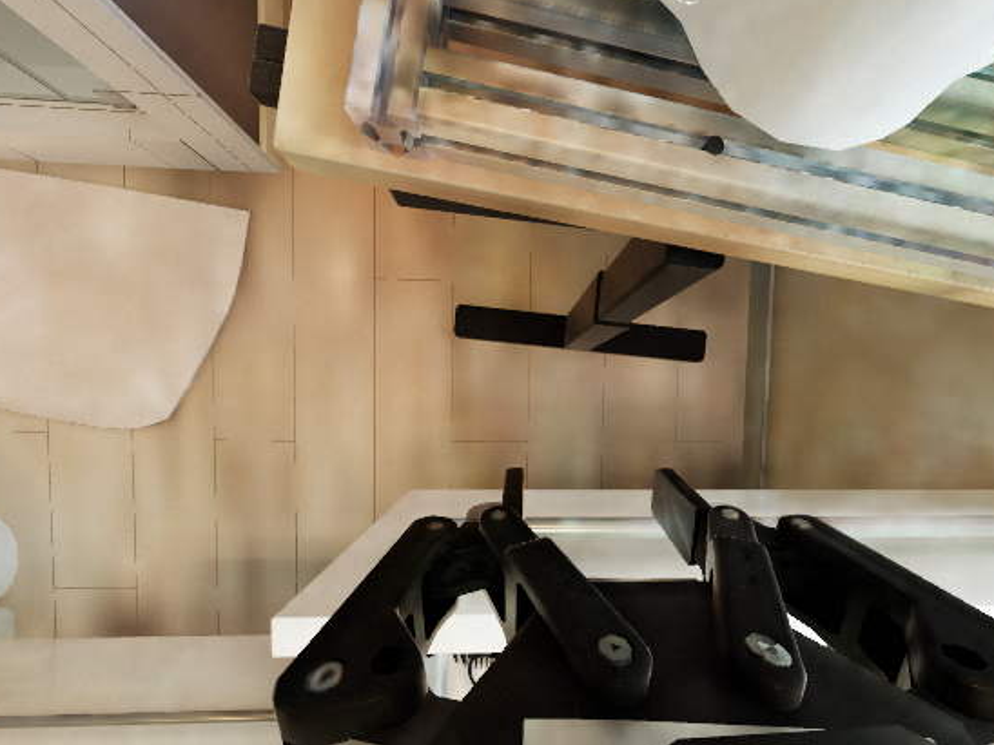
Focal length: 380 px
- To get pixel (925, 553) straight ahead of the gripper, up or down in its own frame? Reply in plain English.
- The gripper should go down.
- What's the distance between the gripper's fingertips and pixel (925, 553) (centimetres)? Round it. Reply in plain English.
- About 26 centimetres from pixel (925, 553).
